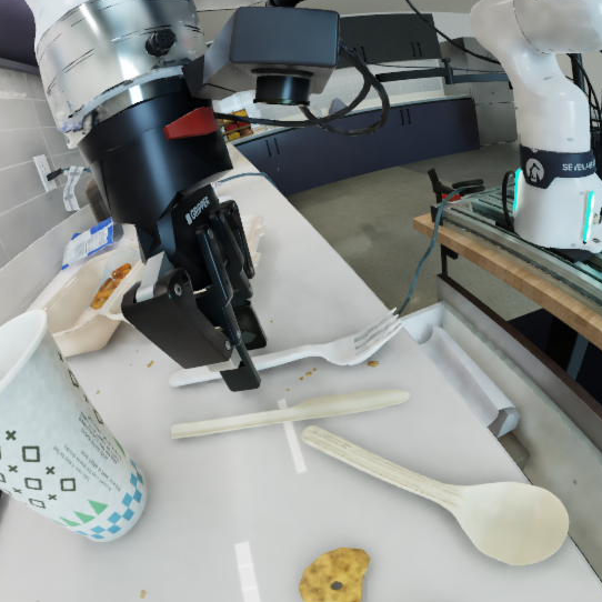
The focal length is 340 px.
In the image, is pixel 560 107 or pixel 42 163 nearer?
pixel 560 107

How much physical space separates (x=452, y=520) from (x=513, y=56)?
522 millimetres

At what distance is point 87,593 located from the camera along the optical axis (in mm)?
111

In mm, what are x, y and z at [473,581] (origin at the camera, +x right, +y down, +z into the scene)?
(68, 112, 92)

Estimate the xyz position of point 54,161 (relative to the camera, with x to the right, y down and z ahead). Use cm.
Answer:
(-77.1, -43.6, 81.9)

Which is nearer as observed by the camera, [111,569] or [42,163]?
[111,569]

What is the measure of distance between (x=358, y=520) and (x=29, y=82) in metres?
1.28

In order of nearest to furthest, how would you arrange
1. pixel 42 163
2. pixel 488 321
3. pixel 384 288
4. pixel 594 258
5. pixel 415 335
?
pixel 594 258 < pixel 488 321 < pixel 415 335 < pixel 42 163 < pixel 384 288

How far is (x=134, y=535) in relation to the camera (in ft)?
0.47

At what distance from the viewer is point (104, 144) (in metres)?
0.12

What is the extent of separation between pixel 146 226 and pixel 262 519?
150mm

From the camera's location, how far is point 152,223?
143mm

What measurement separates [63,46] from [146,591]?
9.96 inches

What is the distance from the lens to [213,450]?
0.19 m

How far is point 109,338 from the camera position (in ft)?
1.11

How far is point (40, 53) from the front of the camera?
0.10 m

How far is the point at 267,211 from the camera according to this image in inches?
22.98
